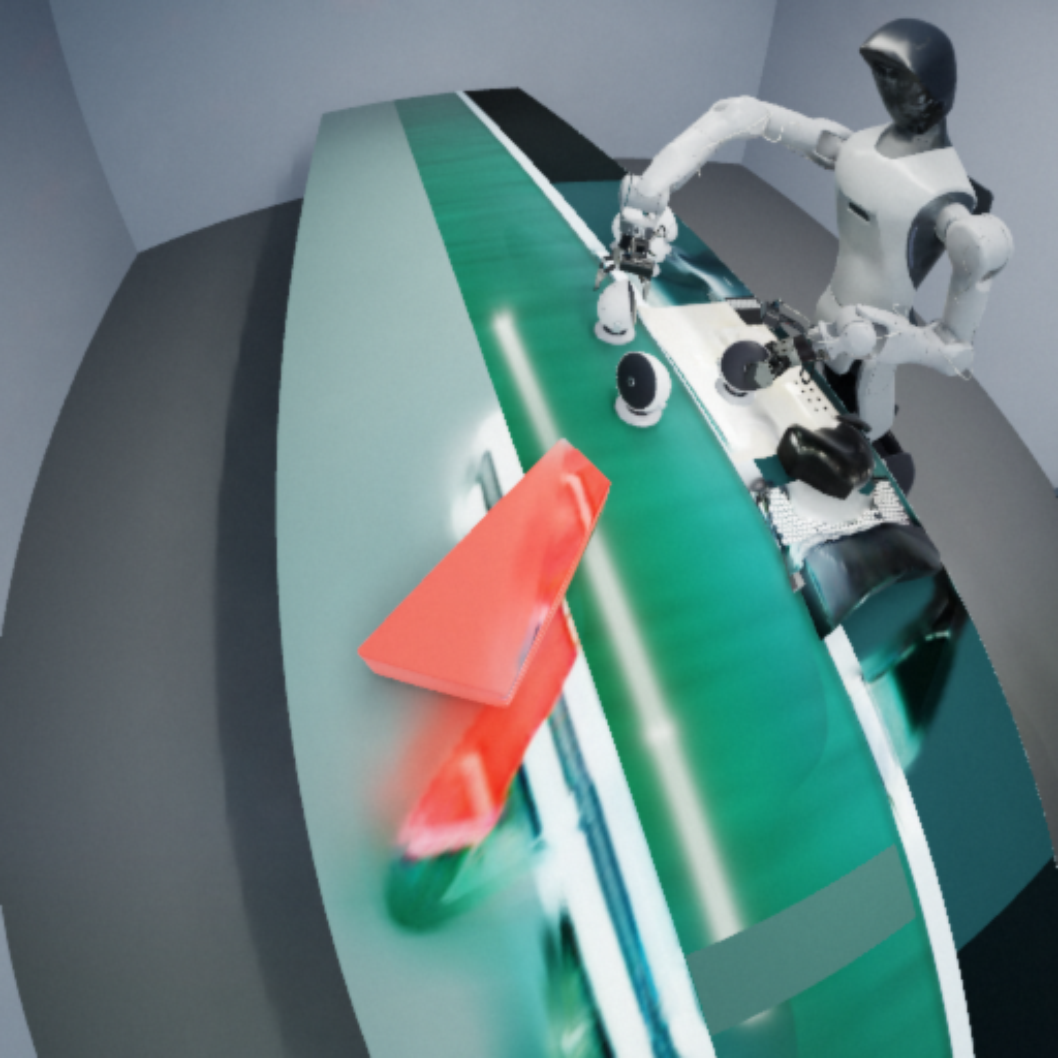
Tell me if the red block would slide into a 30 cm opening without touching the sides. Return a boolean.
true
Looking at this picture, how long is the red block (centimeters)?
40.9 cm
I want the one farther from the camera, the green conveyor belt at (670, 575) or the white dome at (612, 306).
the white dome
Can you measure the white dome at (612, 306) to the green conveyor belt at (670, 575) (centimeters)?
59.8 cm
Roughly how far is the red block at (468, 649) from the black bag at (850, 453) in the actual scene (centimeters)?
82.9 cm
